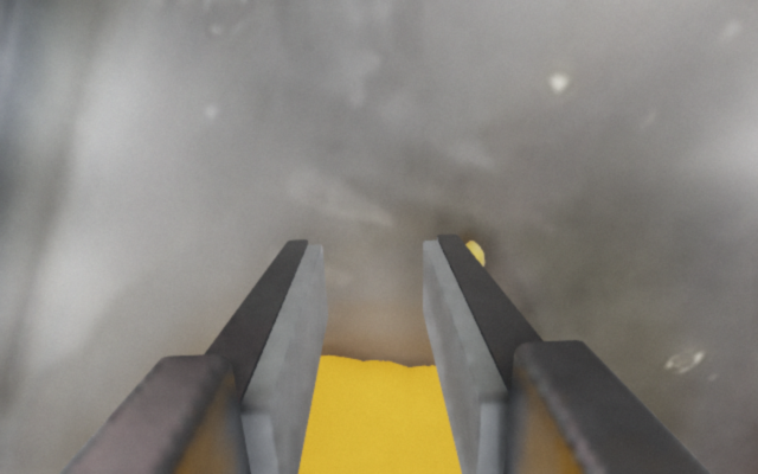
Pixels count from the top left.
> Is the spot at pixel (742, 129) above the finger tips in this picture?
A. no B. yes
B
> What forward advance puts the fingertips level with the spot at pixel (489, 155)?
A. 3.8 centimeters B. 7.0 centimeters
A
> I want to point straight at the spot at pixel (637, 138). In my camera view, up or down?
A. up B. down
A
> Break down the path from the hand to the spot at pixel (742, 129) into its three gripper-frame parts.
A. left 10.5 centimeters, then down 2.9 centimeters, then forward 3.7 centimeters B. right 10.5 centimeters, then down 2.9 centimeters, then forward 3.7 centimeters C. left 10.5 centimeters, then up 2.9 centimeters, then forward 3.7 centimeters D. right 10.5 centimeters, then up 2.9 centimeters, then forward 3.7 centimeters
D
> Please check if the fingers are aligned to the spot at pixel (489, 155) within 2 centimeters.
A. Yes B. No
B
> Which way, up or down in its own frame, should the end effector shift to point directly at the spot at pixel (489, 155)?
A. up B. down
A
